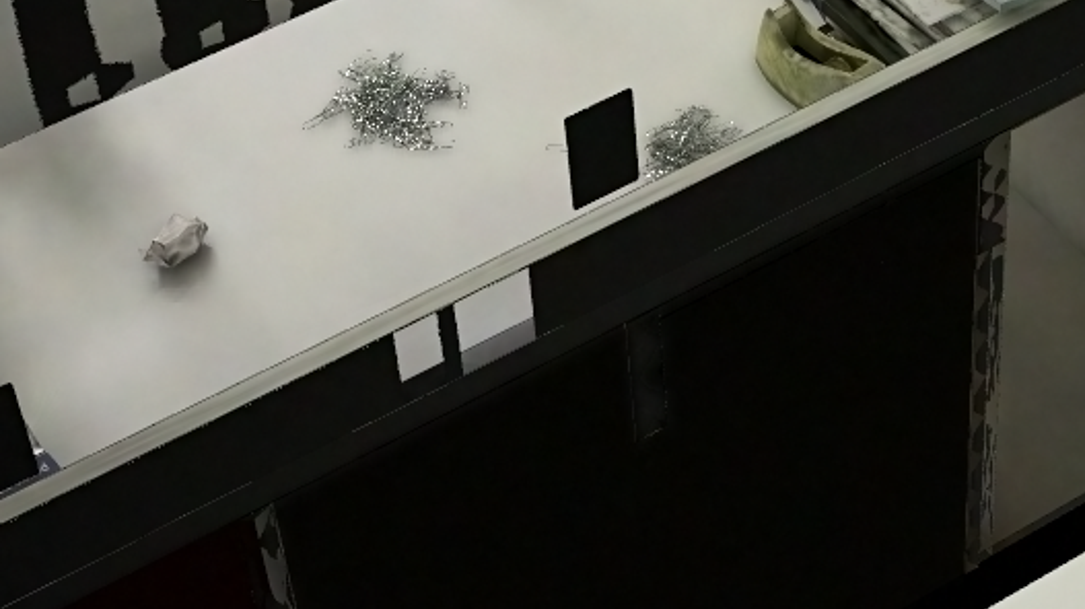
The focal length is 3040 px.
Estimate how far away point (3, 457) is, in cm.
253.8
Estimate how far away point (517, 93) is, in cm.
309.6
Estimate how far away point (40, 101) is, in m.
2.332
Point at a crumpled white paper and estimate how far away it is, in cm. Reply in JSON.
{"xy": [182, 231], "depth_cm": 290.0}
